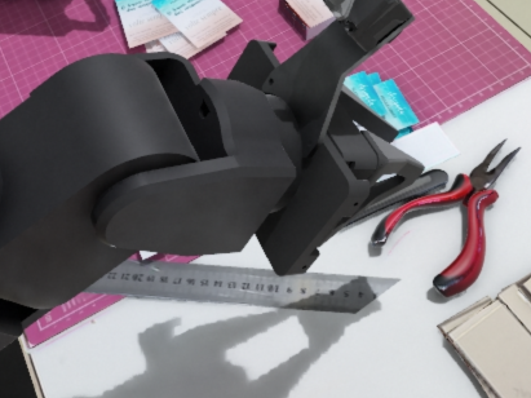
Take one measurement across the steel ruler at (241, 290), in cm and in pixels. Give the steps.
Real span ≈ 2.7 cm
Edge pixels: (240, 304), (243, 267)
Span in the image = sqrt((243 - 240)^2 + (304 - 267)^2) = 37 px
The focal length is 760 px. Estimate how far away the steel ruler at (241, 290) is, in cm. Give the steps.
Distance from the camera = focal length * real span / span in the image = 760 * 2.7 / 37 = 55.5 cm
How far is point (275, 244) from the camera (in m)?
0.36
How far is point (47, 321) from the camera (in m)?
0.55
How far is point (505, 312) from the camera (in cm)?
49.3
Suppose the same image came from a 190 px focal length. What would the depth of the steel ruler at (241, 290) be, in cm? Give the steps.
Distance from the camera = focal length * real span / span in the image = 190 * 2.7 / 37 = 13.9 cm
